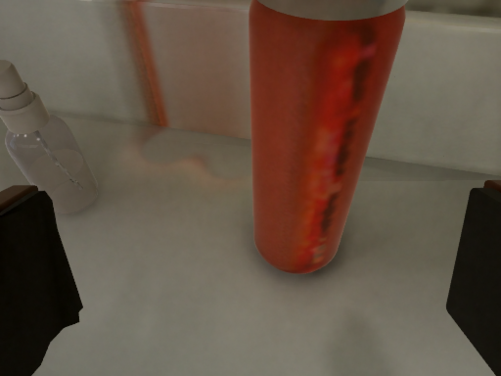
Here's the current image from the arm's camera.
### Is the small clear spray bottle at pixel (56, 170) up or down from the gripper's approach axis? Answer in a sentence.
It's down in the gripper's frame.

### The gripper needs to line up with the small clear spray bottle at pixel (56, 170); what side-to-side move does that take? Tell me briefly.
11.4 cm to the left, roughly.

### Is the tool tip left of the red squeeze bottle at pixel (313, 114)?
Yes.

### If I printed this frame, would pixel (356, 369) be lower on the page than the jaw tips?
Yes.

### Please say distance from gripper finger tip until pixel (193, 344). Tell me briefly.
Around 13.7 cm, I'd say.

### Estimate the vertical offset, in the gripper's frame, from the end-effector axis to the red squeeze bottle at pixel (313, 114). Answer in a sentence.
Shift 1.6 cm up.

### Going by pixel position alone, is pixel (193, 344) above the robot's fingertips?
No.

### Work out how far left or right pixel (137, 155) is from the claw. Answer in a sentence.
My estimate is 9.0 cm to the left.

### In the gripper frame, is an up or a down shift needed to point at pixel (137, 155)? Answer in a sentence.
The gripper should go down.

